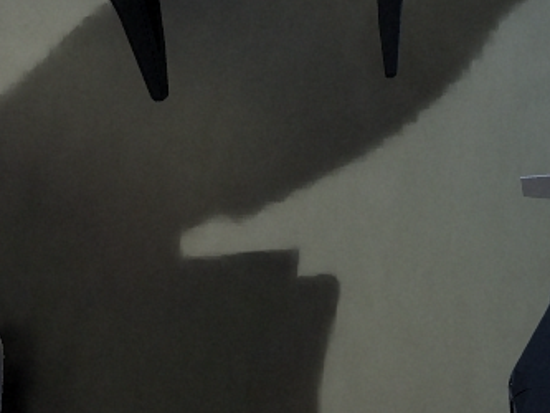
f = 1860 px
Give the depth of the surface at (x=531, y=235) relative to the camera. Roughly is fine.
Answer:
Around 72 centimetres.
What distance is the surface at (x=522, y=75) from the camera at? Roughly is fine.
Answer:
Around 77 centimetres.
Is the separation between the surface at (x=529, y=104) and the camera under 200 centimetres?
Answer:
Yes.
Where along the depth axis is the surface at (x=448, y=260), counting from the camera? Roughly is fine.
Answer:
Around 72 centimetres.
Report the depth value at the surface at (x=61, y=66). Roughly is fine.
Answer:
Around 80 centimetres.
